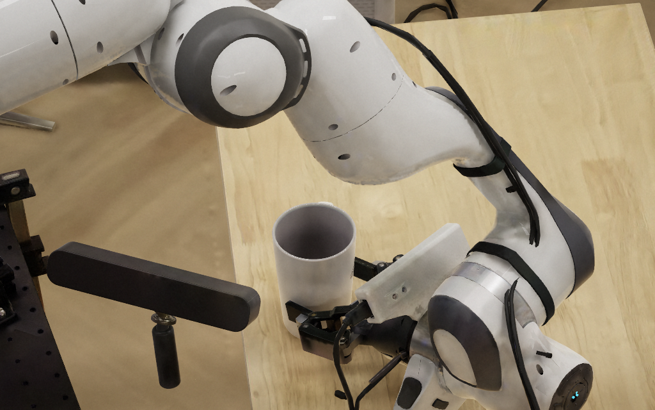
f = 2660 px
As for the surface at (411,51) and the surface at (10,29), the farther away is the surface at (411,51).
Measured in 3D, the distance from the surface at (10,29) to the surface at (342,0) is 0.3 m.
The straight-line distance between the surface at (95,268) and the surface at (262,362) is 0.6 m.
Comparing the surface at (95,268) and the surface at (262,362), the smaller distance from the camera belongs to the surface at (95,268).
